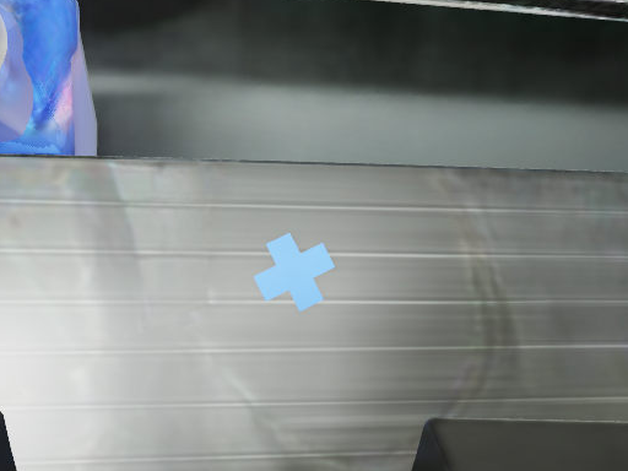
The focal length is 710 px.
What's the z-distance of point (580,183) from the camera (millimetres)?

262mm

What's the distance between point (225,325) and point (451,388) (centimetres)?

7.6cm

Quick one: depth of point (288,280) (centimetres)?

23.1cm

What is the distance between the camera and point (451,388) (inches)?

9.3in

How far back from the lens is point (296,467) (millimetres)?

221mm

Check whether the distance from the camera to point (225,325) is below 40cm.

yes

